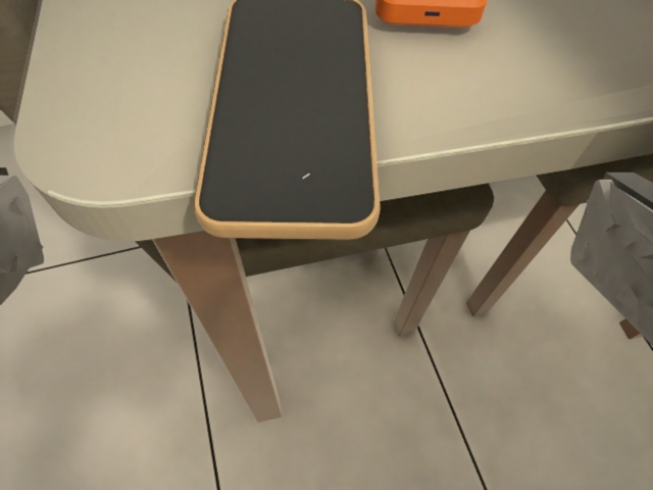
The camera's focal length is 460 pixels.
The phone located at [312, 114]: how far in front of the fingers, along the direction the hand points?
14.8 centimetres
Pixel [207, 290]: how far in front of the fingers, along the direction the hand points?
24.2 centimetres
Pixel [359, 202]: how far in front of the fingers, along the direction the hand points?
10.6 centimetres
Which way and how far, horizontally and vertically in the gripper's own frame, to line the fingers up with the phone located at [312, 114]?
Right 0.1 centimetres, then down 2.0 centimetres
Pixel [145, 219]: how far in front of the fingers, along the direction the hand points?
12.6 centimetres
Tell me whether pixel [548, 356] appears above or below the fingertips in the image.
Below
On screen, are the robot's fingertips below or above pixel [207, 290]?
Above
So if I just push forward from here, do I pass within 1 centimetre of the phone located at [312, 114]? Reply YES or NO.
NO
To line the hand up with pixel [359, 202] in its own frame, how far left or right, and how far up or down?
Right 1.9 centimetres, then down 4.5 centimetres
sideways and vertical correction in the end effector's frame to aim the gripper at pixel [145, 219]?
Left 7.6 centimetres, then down 6.2 centimetres
